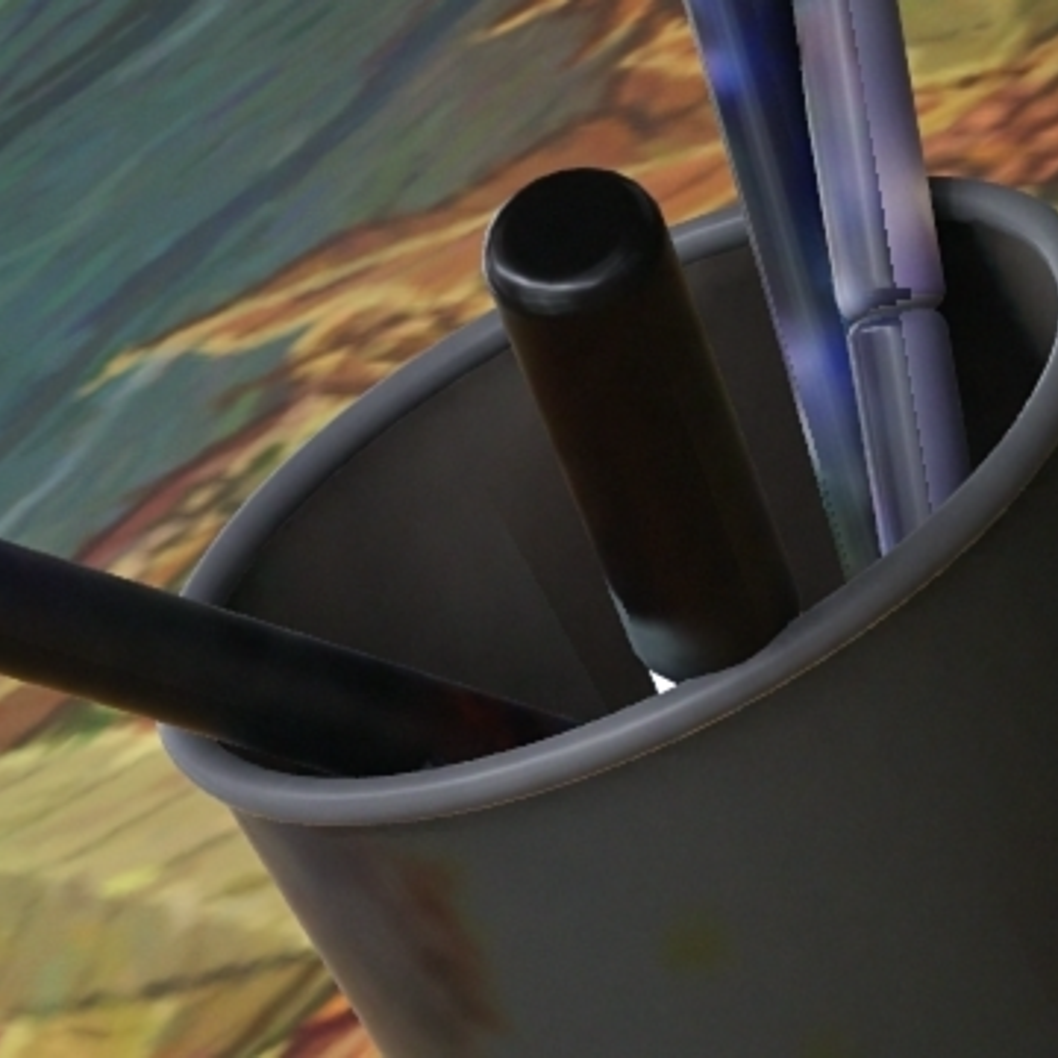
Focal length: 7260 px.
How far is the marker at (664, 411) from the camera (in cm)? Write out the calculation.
Physical span ≈ 1.3 cm
Edges: (554, 452), (725, 389)
Apparent span = √((725 - 554)² + (452 - 389)²) = 182 px
Distance from the camera = focal length × physical span / apparent span = 7260 × 1.3 / 182 = 51.9 cm
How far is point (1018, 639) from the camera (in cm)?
55.8
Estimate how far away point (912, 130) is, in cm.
59.7
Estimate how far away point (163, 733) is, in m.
0.58
